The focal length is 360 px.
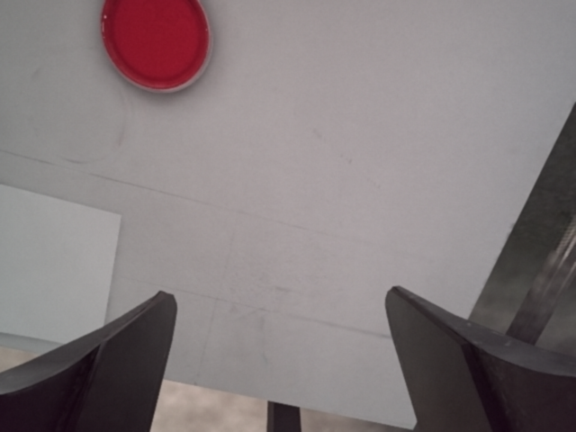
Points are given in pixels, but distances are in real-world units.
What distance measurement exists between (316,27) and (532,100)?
7.41 inches

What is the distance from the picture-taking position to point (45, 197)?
31.1cm

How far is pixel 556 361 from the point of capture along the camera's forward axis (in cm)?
7.2

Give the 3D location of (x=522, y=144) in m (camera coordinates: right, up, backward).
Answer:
(0.201, 0.061, -0.309)

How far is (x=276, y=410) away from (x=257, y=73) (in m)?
0.479

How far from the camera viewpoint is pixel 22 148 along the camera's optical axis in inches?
11.80

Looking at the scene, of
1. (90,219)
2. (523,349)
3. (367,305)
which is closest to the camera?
(523,349)

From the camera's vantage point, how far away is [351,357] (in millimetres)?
373

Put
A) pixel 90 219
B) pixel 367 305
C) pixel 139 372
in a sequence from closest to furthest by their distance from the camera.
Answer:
1. pixel 139 372
2. pixel 90 219
3. pixel 367 305

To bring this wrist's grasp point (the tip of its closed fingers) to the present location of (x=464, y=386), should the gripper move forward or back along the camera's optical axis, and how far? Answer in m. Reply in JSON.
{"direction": "back", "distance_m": 0.055}

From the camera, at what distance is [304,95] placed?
11.50 inches

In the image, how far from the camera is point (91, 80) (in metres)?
0.285

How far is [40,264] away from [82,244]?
46mm

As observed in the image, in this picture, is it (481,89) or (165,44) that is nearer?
(165,44)

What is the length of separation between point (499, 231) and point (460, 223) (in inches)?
1.51

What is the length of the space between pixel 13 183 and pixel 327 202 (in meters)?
0.271

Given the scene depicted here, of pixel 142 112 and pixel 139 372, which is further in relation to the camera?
pixel 142 112

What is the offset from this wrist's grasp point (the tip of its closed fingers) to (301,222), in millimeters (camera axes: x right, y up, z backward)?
(16, 22, -183)

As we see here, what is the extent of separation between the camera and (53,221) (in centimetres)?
31.8

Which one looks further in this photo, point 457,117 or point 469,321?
point 457,117

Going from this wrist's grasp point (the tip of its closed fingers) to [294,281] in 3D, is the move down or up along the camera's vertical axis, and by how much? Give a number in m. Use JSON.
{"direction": "down", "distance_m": 0.034}

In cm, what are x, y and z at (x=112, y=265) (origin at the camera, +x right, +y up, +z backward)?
(-16.2, -4.5, -33.3)

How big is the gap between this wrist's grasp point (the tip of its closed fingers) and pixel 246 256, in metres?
0.196

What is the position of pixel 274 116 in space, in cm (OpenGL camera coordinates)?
(-1.2, 8.2, -29.7)

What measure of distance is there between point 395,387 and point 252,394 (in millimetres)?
154

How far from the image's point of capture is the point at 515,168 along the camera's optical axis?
12.41 inches

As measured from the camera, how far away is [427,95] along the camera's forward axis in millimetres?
294
